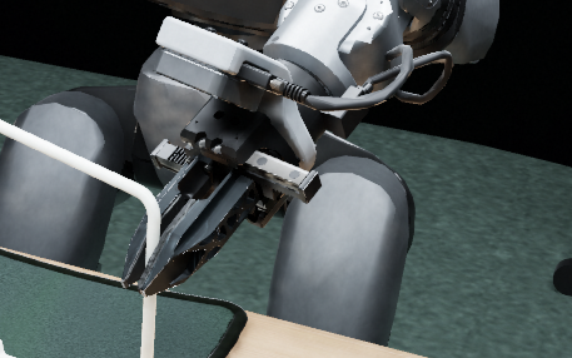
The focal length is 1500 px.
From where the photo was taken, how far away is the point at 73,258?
1154mm

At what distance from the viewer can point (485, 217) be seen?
260.6 centimetres

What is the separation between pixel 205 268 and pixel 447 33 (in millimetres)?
1507

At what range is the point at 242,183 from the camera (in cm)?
74.7

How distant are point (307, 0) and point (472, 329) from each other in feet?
5.05

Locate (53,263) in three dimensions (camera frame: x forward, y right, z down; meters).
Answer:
(1.079, -0.167, 0.061)

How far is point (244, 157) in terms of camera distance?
0.74m

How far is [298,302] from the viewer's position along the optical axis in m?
1.11

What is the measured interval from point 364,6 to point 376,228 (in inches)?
13.85

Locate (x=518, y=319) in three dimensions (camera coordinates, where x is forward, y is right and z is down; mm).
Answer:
(2309, 358, 217)

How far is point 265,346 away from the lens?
1.01 m

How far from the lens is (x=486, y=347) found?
87.79 inches

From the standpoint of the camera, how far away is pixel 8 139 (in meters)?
1.17

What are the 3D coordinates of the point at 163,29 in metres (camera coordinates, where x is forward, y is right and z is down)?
(0.713, -0.058, -0.071)

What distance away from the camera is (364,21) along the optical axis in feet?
2.56
